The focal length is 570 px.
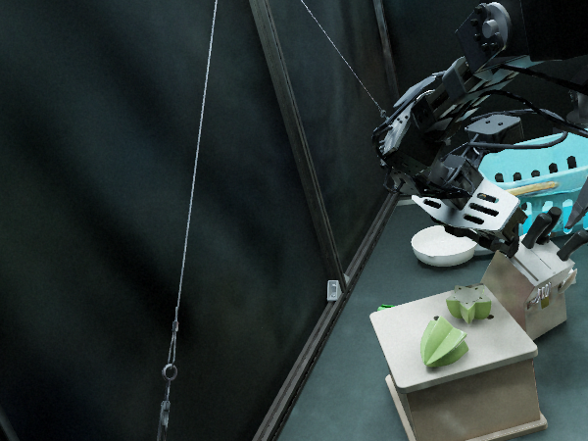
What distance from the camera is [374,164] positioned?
1253 millimetres

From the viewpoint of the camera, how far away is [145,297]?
0.561 metres

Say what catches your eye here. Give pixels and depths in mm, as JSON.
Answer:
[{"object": "black handled knives", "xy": [545, 221], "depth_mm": 688}, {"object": "green toy star fruit", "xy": [461, 306], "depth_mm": 636}]

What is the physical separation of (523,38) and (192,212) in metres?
0.424

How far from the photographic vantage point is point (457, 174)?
2.085ft

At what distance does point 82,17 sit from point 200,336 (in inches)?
13.62

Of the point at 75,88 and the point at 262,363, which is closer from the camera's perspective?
the point at 75,88

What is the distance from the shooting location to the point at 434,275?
972mm

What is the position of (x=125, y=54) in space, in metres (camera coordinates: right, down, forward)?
(-0.167, -0.165, 0.567)

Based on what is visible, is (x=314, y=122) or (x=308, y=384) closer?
(x=308, y=384)

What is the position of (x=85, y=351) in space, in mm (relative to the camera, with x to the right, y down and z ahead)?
(-178, 112, 488)

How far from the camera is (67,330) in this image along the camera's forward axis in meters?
0.472

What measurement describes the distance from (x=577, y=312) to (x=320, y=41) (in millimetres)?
614

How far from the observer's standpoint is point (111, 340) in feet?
1.691

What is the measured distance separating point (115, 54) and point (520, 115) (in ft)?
3.551

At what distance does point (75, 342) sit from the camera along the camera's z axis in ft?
1.573

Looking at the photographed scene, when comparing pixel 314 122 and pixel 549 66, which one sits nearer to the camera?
pixel 314 122

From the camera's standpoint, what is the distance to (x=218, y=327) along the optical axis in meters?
0.667
